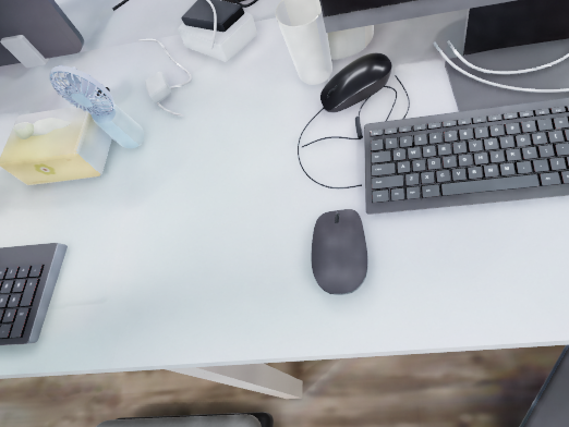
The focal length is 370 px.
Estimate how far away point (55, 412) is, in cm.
122.7
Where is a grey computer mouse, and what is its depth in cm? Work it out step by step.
Position in the image: (330, 266)
Edge pixels: (310, 255), (367, 250)
Apparent span = sqrt((367 - 310)**2 + (255 - 250)**2) = 57 px
True span ~ 6.4 cm
Distance from the camera = focal length * true span / apparent span = 370 * 6.4 / 57 = 41.5 cm
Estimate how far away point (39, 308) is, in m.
0.468
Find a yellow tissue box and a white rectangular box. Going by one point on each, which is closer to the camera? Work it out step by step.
Yellow tissue box: at (57, 133), depth ~ 53.8 cm
White rectangular box: at (245, 28), depth ~ 62.0 cm
Compare the depths: 53.8 < 62.0
Closer to the camera: yellow tissue box
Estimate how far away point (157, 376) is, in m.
1.224
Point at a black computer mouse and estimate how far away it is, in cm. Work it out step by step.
Position in the image: (370, 73)
Edge pixels: (331, 79), (394, 88)
Apparent span = sqrt((394 - 331)**2 + (88 - 79)**2) = 64 px
True span ~ 9.3 cm
Distance from the camera = focal length * true span / apparent span = 370 * 9.3 / 64 = 53.8 cm
